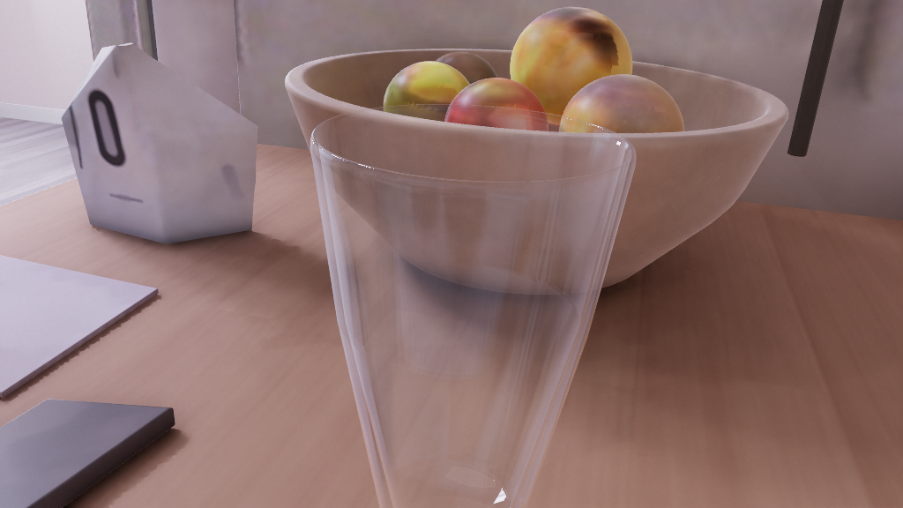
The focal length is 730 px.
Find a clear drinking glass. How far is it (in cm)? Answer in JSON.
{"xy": [502, 318], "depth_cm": 14.0}
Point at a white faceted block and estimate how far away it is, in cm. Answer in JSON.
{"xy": [145, 180], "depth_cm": 44.3}
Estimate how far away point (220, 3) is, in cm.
69.0
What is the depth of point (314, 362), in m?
0.338
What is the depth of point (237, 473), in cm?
26.6
